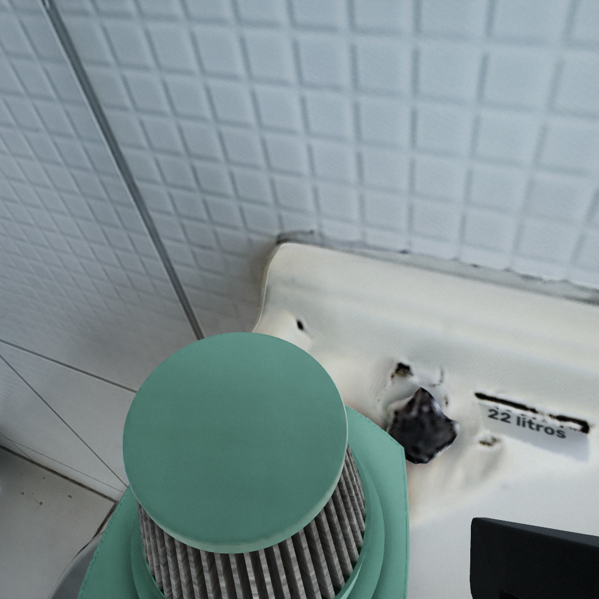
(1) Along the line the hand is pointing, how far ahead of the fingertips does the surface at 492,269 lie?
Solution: around 11.6 centimetres
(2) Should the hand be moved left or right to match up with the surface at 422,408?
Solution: right
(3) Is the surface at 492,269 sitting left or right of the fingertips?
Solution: right
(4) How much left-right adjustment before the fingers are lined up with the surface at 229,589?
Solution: 0.4 centimetres left
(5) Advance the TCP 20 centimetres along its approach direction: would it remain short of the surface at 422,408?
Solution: no
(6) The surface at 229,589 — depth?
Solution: around 12.5 centimetres
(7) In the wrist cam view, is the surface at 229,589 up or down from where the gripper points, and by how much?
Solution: 1.9 centimetres down
